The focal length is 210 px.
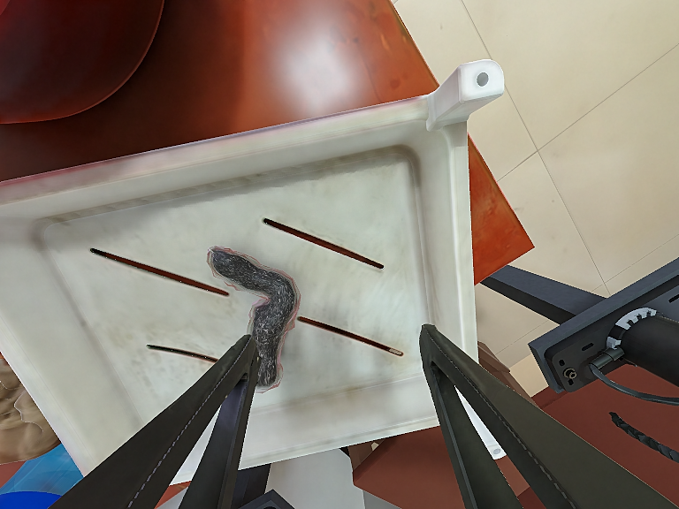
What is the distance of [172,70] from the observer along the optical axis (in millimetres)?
179

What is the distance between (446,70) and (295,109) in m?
0.69

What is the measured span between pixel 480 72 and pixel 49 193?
28.3 centimetres

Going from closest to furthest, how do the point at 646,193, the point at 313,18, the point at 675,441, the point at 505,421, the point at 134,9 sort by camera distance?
the point at 505,421 → the point at 134,9 → the point at 313,18 → the point at 675,441 → the point at 646,193

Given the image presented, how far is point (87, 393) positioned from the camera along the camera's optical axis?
0.679 feet

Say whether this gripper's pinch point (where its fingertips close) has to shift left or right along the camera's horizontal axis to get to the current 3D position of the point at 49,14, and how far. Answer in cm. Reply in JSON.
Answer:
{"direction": "left", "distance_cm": 14.3}

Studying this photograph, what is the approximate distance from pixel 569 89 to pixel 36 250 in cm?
118.6

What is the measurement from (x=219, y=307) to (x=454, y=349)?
0.22 m

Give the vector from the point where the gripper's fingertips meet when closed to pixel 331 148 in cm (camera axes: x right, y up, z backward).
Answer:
(-0.5, 12.1, -7.3)

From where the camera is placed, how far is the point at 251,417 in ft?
0.80

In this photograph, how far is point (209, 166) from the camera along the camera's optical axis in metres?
0.16

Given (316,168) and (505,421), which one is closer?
(505,421)

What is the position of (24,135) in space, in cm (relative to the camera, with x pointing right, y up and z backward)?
(-27.1, 10.2, -18.4)

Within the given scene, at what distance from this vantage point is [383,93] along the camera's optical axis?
7.58 inches

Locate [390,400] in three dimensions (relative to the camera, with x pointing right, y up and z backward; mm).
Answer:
(55, -159, -232)

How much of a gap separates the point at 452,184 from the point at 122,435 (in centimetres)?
40.5

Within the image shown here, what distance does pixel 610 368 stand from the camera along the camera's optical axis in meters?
0.27

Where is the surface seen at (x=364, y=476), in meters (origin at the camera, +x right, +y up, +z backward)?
(0.057, -0.501, -0.482)

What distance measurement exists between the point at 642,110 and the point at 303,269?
1192mm

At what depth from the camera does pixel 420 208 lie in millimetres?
205

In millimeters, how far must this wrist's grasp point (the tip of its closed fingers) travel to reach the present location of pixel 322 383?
188

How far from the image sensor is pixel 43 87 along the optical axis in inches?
5.18

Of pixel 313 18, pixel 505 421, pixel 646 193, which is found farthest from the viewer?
pixel 646 193

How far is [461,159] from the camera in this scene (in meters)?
0.16

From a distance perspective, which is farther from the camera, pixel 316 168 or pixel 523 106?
pixel 523 106

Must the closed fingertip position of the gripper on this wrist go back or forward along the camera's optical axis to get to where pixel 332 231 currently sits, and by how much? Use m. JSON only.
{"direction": "forward", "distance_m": 0.114}

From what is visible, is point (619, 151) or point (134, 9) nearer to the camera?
point (134, 9)
